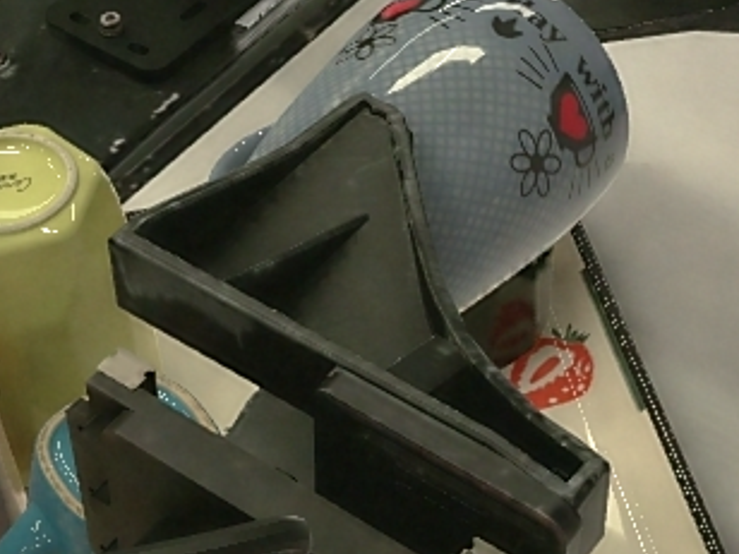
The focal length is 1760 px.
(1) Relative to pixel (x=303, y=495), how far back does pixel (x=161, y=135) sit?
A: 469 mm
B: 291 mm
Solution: A
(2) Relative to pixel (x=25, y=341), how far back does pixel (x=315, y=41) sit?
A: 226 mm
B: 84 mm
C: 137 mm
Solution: A
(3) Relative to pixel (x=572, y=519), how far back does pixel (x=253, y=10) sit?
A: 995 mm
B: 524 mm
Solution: B
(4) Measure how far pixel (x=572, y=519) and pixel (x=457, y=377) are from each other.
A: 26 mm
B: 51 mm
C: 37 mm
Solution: C
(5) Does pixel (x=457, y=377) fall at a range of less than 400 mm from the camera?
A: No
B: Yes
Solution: B
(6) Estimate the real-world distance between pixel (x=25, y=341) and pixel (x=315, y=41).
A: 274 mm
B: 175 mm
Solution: A
